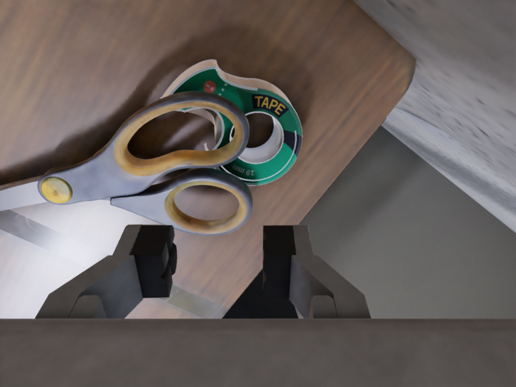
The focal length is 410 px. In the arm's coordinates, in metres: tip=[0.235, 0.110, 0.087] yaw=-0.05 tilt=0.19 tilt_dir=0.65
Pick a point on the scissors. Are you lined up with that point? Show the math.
Scissors: pixel (87, 179)
Where the gripper would land: (210, 155)
Offset right in the image: about -0.064 m
Offset up in the image: about -0.013 m
Image right, in the arm's axes = (cos(yaw), sin(yaw)) = (cos(-0.05), sin(-0.05)) = (0.999, -0.050)
Image up, in the arm's axes = (-sin(yaw), cos(yaw)) = (0.050, 0.999)
Move = offset right * image right + offset up * image up = -0.064 * (0.999, -0.050) + (-0.013) * (0.050, 0.999) = (-0.065, -0.010) m
Goal = tip + move = (0.235, 0.110) + (-0.065, -0.010) = (0.170, 0.100) m
Distance to move = sqrt((-0.065)^2 + (-0.010)^2) = 0.066 m
Lined up (within 0.02 m)? 0.066 >= 0.02, so no
